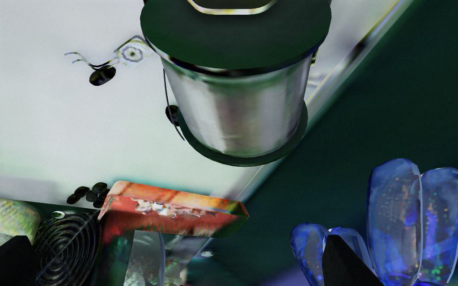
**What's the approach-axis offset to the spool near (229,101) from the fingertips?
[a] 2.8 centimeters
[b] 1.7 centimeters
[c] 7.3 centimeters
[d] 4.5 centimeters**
[d]

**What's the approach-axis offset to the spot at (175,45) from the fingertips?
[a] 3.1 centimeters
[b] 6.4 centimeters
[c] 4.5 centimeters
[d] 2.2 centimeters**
[c]

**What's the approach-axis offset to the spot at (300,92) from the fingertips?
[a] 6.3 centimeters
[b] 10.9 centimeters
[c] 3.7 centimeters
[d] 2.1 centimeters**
[a]

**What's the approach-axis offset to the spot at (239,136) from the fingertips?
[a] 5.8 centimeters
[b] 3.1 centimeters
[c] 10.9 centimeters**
[a]

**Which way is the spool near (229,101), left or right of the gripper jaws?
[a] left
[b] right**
[b]

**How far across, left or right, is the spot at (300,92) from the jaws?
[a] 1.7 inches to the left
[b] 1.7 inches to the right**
[b]

